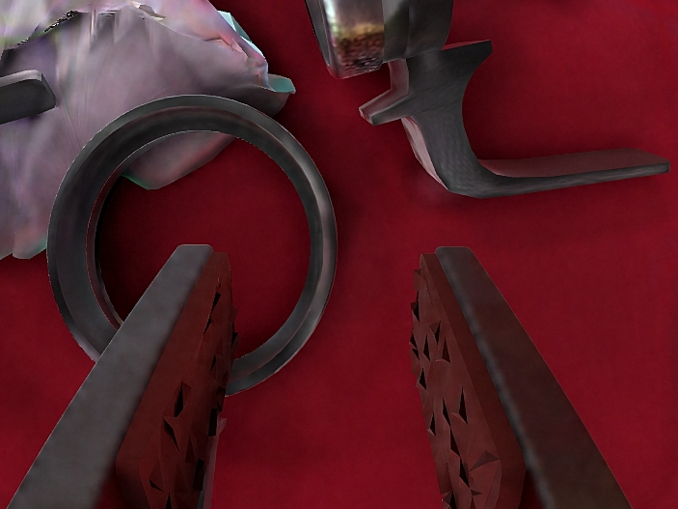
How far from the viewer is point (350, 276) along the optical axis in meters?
0.134

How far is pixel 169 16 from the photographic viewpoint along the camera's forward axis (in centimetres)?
10.7

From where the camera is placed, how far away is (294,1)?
135 millimetres

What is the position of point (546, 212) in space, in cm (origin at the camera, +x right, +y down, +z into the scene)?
(5.9, -1.2, 13.5)

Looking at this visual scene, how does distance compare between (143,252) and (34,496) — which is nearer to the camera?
(34,496)

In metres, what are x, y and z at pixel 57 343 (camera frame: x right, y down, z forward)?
(-0.084, 0.026, 0.132)

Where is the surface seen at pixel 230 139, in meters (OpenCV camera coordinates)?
(-0.029, -0.031, 0.132)

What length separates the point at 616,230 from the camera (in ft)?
0.445

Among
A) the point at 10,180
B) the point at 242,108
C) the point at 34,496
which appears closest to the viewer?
the point at 34,496

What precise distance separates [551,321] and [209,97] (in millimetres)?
109

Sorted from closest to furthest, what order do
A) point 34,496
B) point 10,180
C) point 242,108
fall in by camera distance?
1. point 34,496
2. point 242,108
3. point 10,180

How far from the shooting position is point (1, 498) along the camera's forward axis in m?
0.131

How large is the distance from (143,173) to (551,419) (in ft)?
0.404

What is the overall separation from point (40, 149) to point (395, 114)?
0.344 ft

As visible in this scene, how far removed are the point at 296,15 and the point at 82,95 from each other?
67 millimetres

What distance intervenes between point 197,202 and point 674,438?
6.68 inches

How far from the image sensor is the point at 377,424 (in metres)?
0.134

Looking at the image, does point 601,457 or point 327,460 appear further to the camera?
point 327,460

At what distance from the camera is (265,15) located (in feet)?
0.442

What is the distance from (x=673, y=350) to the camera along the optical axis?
0.136 meters

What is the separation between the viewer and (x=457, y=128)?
0.109 metres

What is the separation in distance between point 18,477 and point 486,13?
0.210 metres

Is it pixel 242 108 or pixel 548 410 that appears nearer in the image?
pixel 548 410
